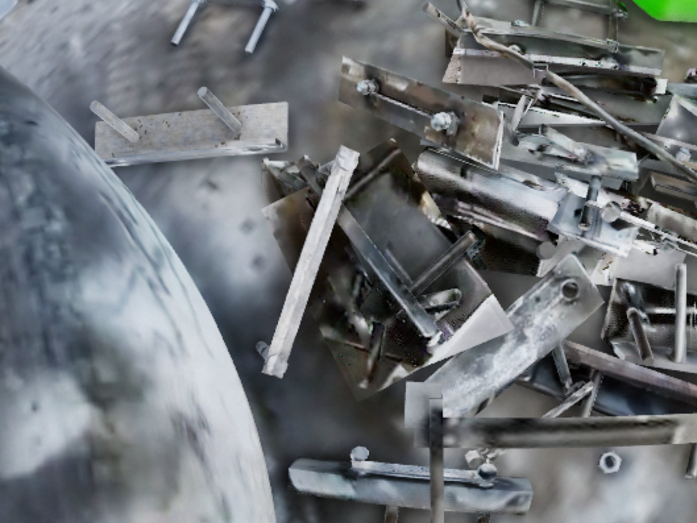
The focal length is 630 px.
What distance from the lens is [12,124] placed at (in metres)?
0.278

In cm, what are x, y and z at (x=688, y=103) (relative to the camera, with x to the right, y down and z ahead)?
(23.3, -11.0, 38.3)

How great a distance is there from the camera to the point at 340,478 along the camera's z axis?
38.5cm

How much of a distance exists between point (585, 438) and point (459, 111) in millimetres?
293

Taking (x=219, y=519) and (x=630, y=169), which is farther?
(x=630, y=169)

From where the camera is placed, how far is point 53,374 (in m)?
0.222

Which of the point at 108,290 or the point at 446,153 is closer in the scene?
the point at 108,290

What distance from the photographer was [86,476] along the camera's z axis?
21.1 cm

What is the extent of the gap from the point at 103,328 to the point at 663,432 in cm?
20.4

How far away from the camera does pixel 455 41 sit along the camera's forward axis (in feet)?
1.623

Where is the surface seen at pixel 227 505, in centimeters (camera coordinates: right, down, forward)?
(-5.8, 11.1, 27.3)

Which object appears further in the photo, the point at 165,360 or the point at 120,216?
the point at 120,216

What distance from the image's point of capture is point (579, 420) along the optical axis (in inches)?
5.35

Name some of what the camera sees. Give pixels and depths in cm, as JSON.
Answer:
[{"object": "metal bracket", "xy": [391, 240], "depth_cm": 40.5}]

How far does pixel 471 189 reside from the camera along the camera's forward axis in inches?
15.79

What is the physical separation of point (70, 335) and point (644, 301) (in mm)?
358

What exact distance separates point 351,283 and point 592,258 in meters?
0.164

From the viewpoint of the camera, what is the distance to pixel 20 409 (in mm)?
214
